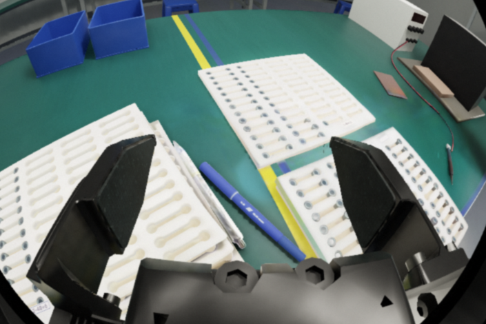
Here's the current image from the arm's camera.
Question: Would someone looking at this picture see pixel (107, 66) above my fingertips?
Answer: Yes.

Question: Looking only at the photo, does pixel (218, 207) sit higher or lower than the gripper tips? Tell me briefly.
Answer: In the photo, pixel (218, 207) appears lower than the gripper tips.

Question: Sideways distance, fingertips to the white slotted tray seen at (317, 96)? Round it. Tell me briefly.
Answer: Approximately 5 in to the right.

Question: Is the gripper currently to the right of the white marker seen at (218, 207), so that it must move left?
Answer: Yes

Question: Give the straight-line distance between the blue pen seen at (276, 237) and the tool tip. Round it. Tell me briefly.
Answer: 6 in.

